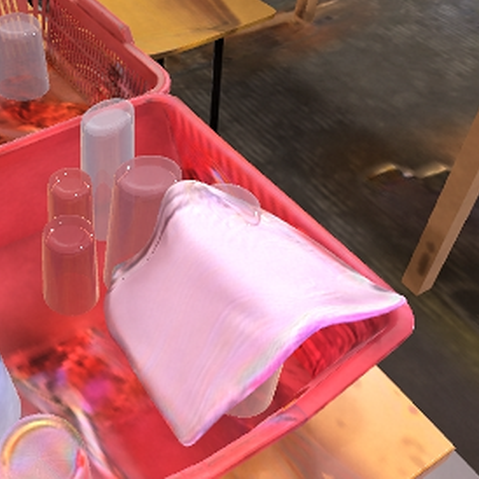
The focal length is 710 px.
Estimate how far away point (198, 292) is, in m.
0.50
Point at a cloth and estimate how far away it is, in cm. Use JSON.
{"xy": [256, 306], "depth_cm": 47.4}
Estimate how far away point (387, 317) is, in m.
0.52
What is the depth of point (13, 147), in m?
0.63
